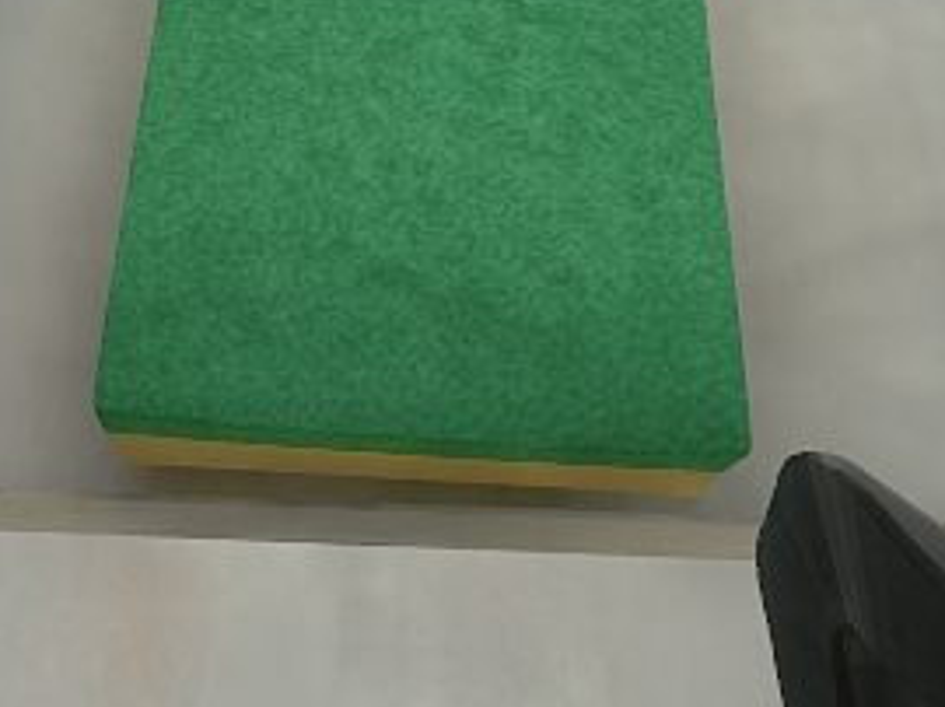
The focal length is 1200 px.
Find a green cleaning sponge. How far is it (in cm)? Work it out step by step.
Position in the image: (414, 260)
Edges: (147, 69), (713, 102)
Span in pixels = √((713 − 147)² + (102 − 69)²) = 567 px
True span ≈ 6.6 cm
Distance = focal length × true span ÷ span in pixels = 1200 × 6.6 ÷ 567 = 14.0 cm
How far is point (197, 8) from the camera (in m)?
0.147
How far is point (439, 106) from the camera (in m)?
0.140
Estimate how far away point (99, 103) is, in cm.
16.8
